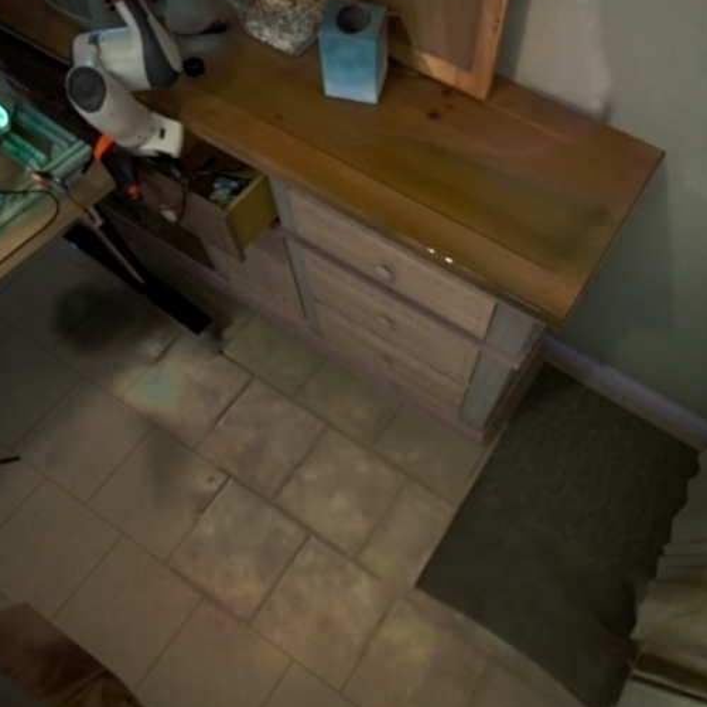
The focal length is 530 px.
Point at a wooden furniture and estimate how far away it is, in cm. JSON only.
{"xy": [331, 324], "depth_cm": 158.7}
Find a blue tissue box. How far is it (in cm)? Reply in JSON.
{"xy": [366, 37], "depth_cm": 99.2}
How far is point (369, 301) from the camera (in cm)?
132.7
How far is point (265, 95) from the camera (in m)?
1.099
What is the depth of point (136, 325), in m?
1.865
